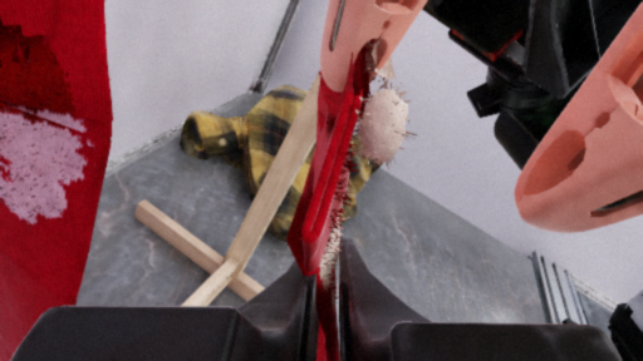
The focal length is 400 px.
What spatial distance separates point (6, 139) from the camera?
4.59 inches

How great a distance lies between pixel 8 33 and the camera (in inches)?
4.10

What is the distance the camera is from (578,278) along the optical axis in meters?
0.887

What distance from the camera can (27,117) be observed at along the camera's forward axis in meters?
0.112

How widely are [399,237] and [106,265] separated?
46.0 cm

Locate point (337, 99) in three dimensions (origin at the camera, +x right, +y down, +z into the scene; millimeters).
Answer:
(4, -23, 114)

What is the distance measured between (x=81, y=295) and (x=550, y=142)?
435 mm

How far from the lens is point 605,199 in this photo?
0.190ft

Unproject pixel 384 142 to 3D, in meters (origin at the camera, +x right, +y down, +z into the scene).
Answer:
(0.014, -0.009, 0.090)

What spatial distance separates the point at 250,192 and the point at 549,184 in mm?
549

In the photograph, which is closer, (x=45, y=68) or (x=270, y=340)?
(x=270, y=340)

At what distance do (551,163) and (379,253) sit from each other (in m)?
0.588

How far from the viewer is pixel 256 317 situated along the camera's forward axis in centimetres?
7.8

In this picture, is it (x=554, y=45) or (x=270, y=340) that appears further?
(x=554, y=45)

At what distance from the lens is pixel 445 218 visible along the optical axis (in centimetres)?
82.4

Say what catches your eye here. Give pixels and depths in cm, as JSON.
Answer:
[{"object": "red sock", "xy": [314, 214], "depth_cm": 8.4}, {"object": "wooden rack", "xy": [308, 113], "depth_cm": 33.6}]

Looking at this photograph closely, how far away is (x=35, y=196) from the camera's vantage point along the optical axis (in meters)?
0.128

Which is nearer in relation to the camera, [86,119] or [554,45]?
[86,119]
